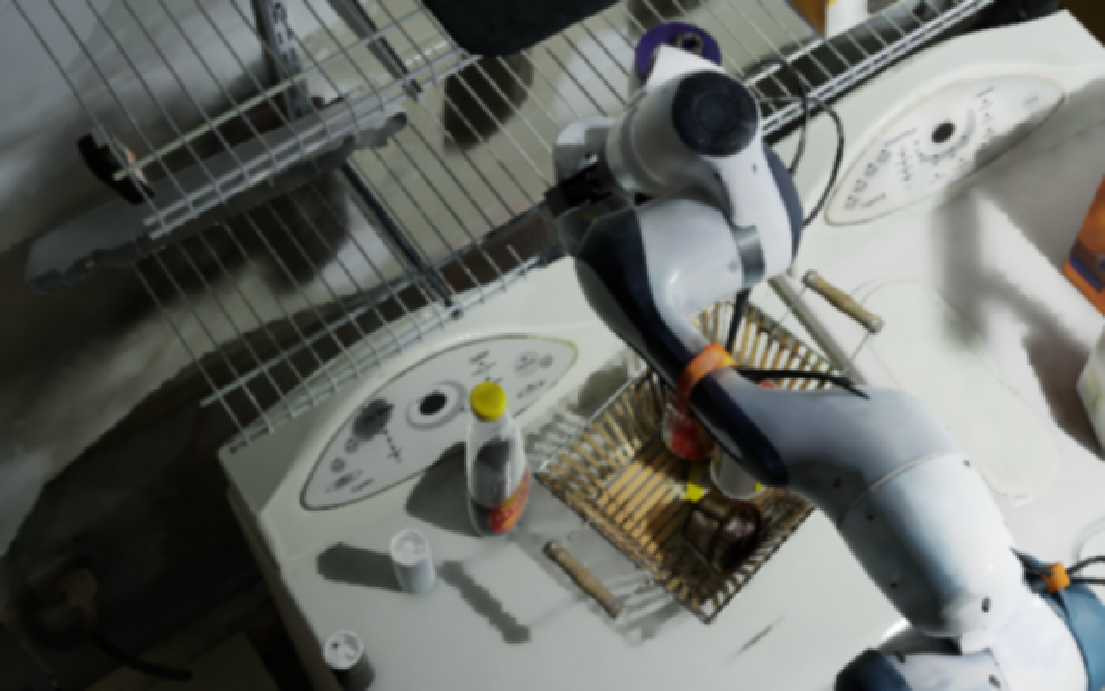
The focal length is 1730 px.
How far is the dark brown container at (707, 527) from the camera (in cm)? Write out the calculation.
True size ≈ 7.9 cm
Opposite edges: (697, 554), (749, 502)
Apparent size = √((749 - 697)² + (554 - 502)²) = 74 px
Distance from the camera = focal length · true size / apparent size = 1730 · 7.9 / 74 = 184.7 cm
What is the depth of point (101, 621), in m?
2.513
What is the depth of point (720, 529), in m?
1.855
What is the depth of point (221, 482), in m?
2.420
